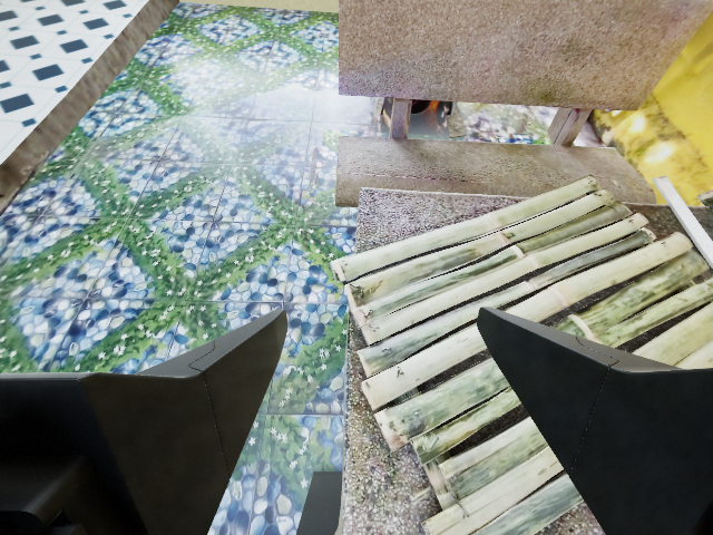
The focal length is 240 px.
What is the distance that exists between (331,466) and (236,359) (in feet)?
2.97

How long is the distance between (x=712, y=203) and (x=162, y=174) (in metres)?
1.96

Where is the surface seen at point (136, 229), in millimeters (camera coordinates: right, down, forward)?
(-1017, -178, 1106)

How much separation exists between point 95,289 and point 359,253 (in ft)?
3.99

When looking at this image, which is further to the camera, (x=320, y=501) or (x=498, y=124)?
(x=498, y=124)

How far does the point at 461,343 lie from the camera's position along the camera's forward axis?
325 millimetres

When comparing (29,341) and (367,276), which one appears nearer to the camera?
(367,276)

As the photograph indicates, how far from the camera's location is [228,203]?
1186mm

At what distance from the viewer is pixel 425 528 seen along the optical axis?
249 millimetres

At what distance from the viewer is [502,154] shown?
2.951 ft

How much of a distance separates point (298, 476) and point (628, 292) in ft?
3.05

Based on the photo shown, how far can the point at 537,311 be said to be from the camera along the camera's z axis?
1.131 ft

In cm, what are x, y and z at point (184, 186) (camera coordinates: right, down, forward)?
(-88.3, -41.4, 122.8)

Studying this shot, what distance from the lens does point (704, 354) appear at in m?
0.34

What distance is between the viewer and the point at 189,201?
3.898ft

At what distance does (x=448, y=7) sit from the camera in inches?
26.80

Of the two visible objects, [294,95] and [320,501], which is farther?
[294,95]
